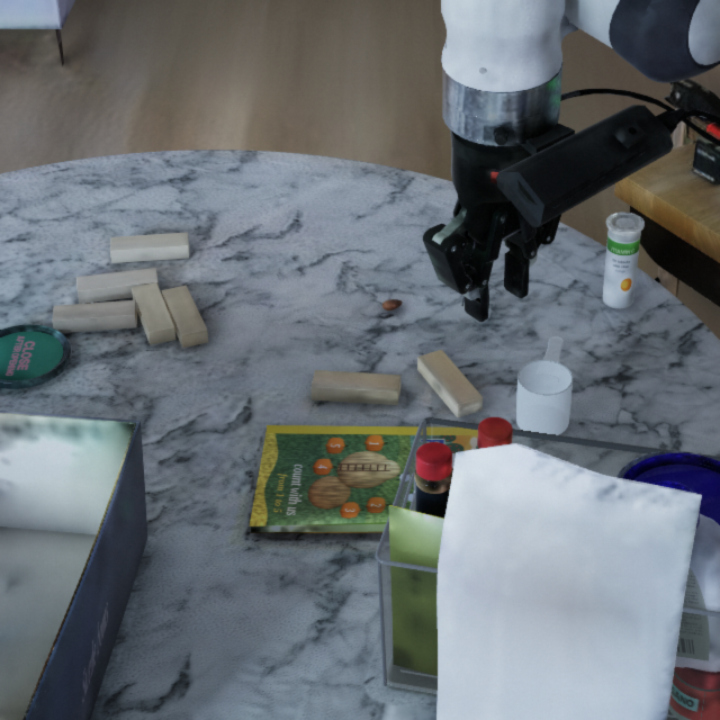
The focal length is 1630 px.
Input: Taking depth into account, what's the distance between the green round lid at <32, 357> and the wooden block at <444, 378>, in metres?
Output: 0.37 metres
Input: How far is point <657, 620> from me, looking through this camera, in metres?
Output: 1.02 metres
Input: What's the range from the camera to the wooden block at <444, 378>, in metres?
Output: 1.40 metres
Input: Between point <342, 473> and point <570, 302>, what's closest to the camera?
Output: Point <342, 473>
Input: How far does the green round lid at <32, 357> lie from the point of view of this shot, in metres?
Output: 1.45 metres
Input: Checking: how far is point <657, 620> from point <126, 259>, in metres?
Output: 0.74 metres
